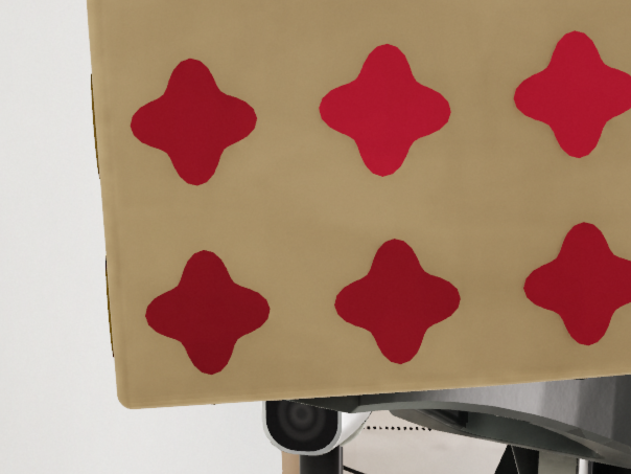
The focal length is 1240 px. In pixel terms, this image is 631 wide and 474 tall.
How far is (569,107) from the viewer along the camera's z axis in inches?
4.75

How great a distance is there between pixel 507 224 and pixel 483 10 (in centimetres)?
2.1

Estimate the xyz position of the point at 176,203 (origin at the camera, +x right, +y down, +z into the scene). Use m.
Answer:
(-0.013, -0.003, 0.119)

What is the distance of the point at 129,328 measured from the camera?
4.74 inches

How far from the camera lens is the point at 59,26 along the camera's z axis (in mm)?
548

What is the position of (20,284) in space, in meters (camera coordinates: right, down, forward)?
(-0.123, 0.020, 0.512)

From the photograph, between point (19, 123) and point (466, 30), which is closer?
point (466, 30)

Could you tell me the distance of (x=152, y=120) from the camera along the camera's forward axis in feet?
0.388

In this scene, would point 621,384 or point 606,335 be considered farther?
point 621,384

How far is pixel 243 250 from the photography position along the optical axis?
12.0cm

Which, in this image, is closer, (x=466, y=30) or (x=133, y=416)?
(x=466, y=30)

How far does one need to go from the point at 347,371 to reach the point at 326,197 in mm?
17

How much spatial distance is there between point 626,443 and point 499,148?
0.238 feet

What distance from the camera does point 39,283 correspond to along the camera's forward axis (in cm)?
52.7

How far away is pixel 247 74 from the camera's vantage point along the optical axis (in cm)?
11.9

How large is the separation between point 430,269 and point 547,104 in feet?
0.064

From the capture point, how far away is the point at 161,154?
4.68 inches
